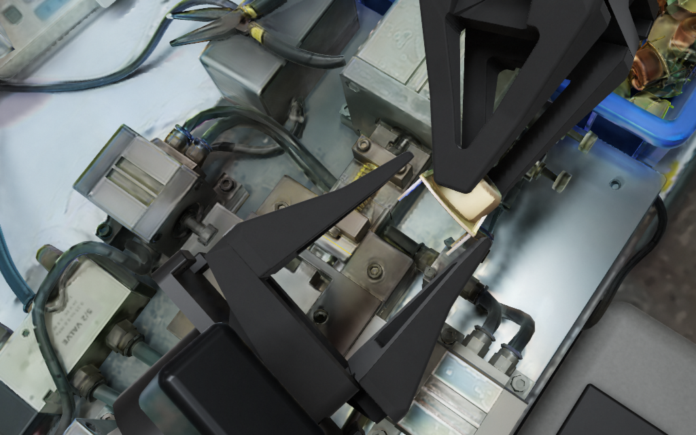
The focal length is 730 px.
[request] Give the depth of the pliers located at (219, 29) relative to the camera.
[reply] 48.1 centimeters
[request] Give the depth of the black cable located at (660, 234) relative to the camera.
[reply] 52.3 centimeters
[request] Give the depth of the point at (278, 238) relative to the camera.
[reply] 25.2 centimeters
